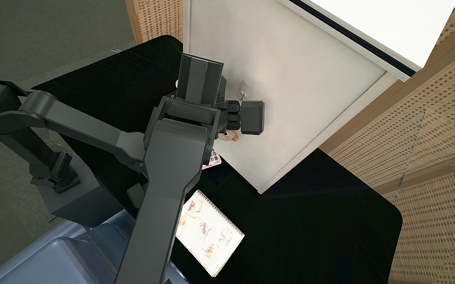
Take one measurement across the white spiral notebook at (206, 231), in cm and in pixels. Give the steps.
Real size ~ 14.9 cm
Endpoints: (189, 250), (224, 214)
Size in pixels = sqrt((224 - 189)**2 + (250 - 214)**2) = 50 px
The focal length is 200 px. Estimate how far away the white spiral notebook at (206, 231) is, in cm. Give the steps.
Depth = focal length * real size / size in pixels = 200 * 14.9 / 50 = 59.6 cm
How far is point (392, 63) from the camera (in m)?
0.23
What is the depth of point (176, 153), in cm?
21.2
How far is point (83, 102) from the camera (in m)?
0.78
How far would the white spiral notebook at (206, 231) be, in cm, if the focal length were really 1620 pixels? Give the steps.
Depth = focal length * real size / size in pixels = 1620 * 14.9 / 50 = 482.8 cm
